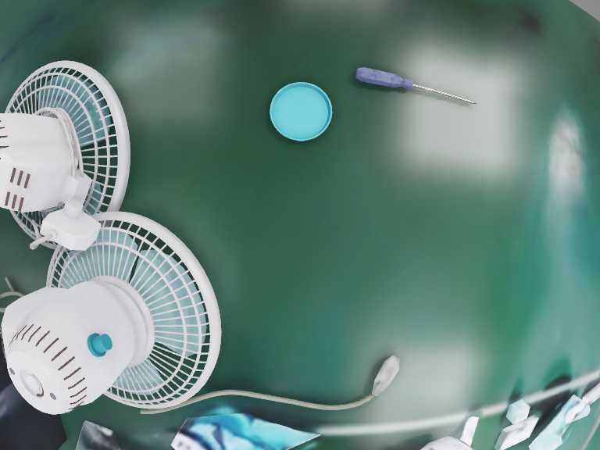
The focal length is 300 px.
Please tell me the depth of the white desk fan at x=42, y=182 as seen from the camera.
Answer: Roughly 18.3 cm from the viewpoint.
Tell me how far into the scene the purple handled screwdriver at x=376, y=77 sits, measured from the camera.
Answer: Around 26.1 cm.
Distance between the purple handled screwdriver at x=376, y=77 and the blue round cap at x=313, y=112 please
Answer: Somewhere around 7.1 cm.
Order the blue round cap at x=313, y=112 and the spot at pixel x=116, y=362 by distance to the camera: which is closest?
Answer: The spot at pixel x=116, y=362.
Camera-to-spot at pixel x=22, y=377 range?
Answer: It's about 13.5 cm away.
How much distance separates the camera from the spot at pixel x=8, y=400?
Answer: Maybe 21.1 cm.
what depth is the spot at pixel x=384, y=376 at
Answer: About 28.8 cm.
